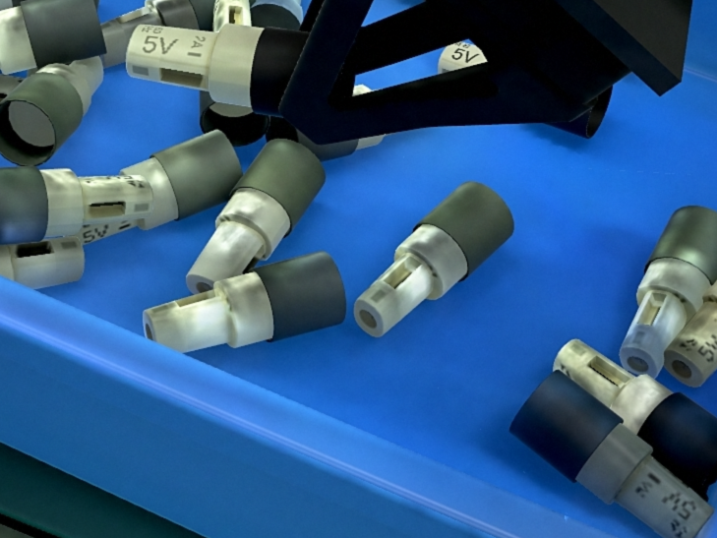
1. Depth to the spot at <18, 426>, please. Roughly is fine. Don't use digits.
Forty-five centimetres.
2. Depth to the assembly seen at <426, 263>, please. Roughly is fine. Don't use digits.
Fifty centimetres.
3. Depth to the cream component seen at <228, 67>, please. Roughly is fine. Don't use digits.
Forty-three centimetres.
4. Depth to the spot at <178, 77>, please. Roughly is fine. Don't use digits.
Forty-four centimetres.
5. Depth to the spot at <390, 281>, please. Roughly is fine. Don't use digits.
Fifty centimetres.
6. Depth to the spot at <169, 378>, please. Roughly is fine. Don't use digits.
Thirty-nine centimetres.
